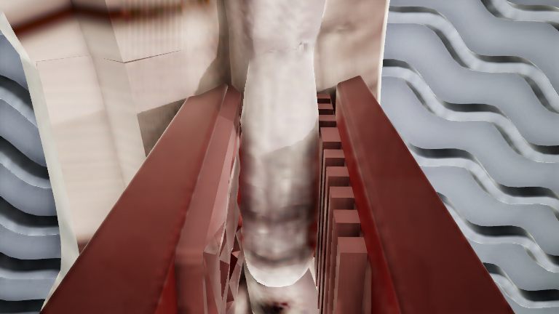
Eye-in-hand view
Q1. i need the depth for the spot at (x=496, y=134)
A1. ~4.8 inches.

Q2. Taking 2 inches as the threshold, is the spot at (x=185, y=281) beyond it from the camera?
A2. No.

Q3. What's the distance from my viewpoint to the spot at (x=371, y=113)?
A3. ~2.4 inches.

